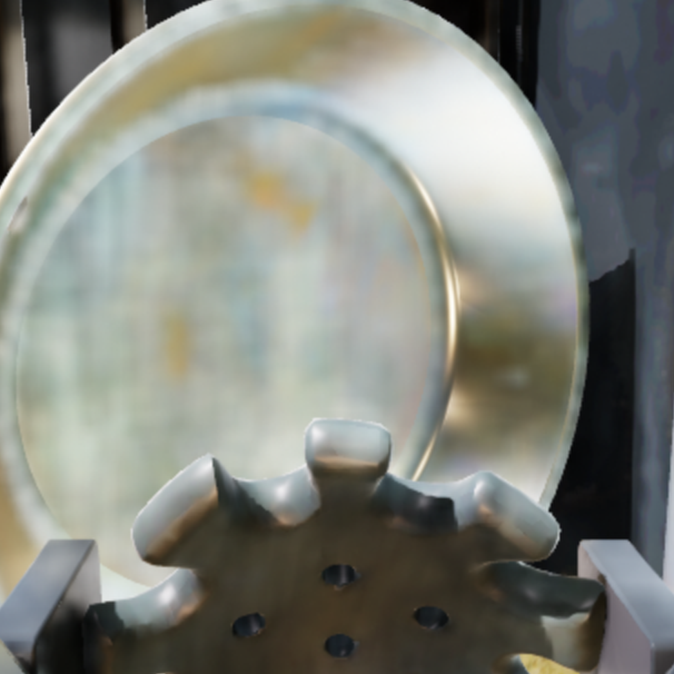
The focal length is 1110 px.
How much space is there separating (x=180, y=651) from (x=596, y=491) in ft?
1.221

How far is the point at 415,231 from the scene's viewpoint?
463 mm

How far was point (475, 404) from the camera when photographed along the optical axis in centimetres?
48.1

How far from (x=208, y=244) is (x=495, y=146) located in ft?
0.390

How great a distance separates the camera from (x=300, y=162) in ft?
1.384

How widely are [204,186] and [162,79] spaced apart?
0.051 m

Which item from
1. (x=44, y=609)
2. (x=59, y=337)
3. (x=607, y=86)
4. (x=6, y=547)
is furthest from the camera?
(x=607, y=86)

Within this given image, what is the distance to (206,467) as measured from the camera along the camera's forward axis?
5.40 inches

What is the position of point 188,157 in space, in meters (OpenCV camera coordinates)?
(-0.053, -0.063, 0.393)

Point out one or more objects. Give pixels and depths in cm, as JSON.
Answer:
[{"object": "dark pasta server", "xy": [416, 667], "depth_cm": 16.9}]

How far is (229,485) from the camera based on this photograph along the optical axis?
0.462 feet

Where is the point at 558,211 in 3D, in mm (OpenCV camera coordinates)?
(88, -50, 442)

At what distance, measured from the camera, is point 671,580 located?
452 mm

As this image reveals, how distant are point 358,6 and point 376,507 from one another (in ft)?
0.837

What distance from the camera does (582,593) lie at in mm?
147

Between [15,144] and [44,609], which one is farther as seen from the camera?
[15,144]

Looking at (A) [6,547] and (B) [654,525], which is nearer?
(A) [6,547]

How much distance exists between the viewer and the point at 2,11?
0.348m
